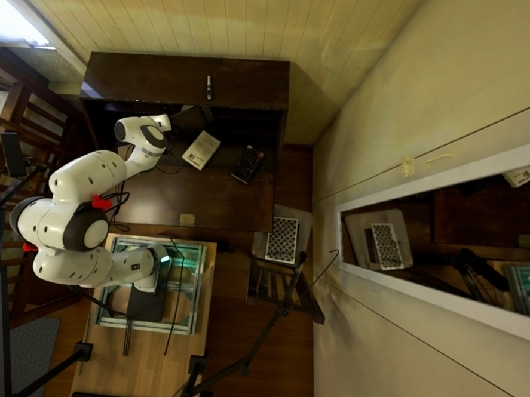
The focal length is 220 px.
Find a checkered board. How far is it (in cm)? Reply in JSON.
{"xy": [281, 244], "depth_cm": 138.7}
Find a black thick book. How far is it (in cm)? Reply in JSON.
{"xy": [257, 160], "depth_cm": 118.6}
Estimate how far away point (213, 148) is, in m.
1.214
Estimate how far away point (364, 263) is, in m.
1.020
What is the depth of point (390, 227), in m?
0.851
